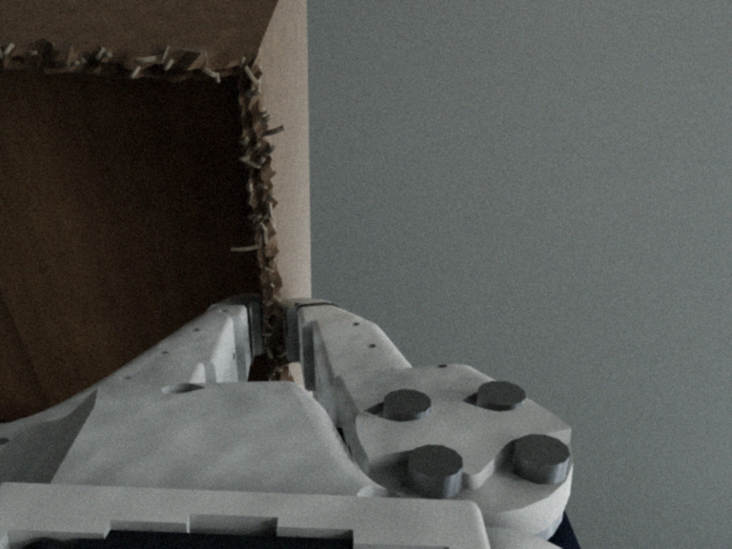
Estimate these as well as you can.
[request] Looking at this photo, what's the depth of the spot at (76,317)? Give it in cm. Return JSON.
[reply] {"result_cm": 20.8}
[request] Of the spot at (31,327) and the spot at (235,22), which sits deeper in the scene? Return JSON.
[reply] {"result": "spot at (31,327)"}
[request] Could you estimate how far the spot at (205,477) is from the camera? Give it in cm. Return JSON.
[reply] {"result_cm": 6.4}
[request] Can you measure the spot at (271,302) to the spot at (465,488)? Give it in cm. Return JSON.
[reply] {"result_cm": 8.1}
